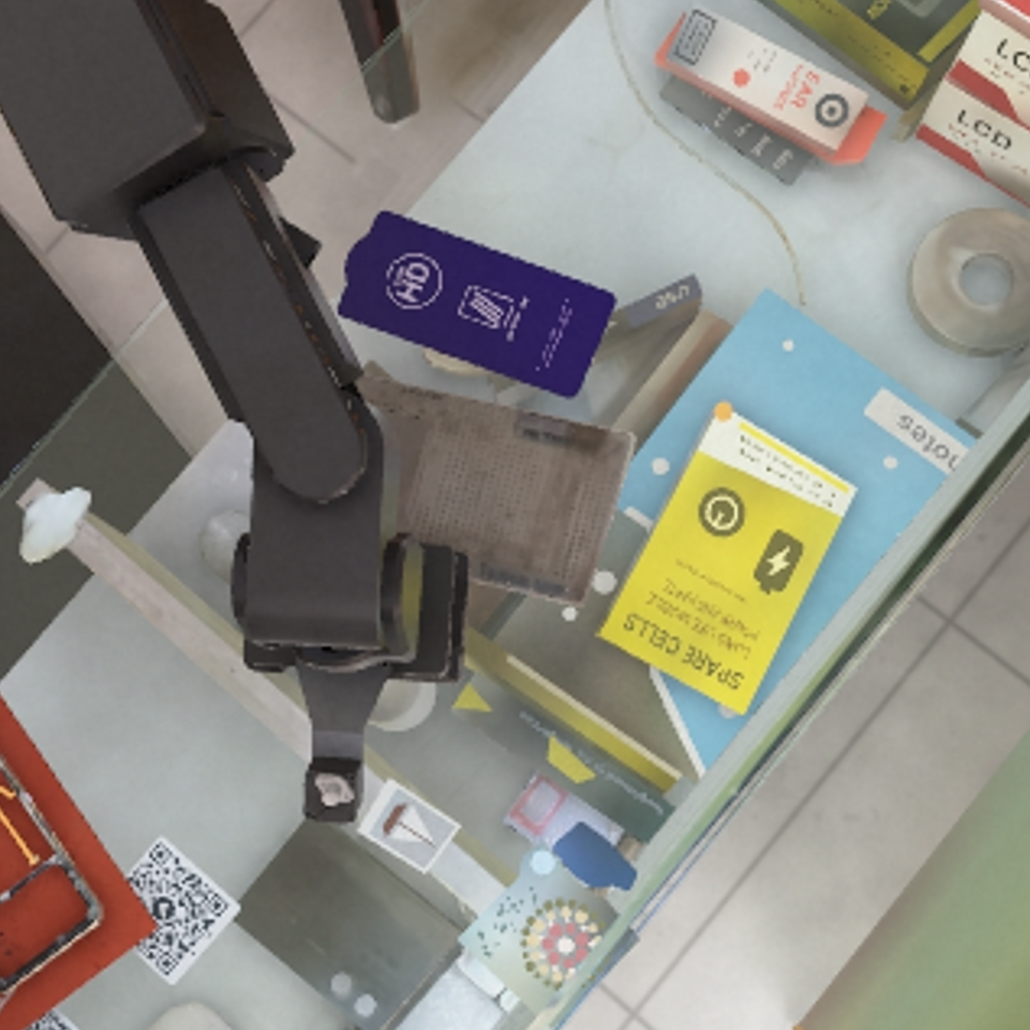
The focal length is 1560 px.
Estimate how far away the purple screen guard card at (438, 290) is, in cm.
95.6
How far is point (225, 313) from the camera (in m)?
0.662
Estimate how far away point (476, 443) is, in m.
0.922
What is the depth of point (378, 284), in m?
0.953
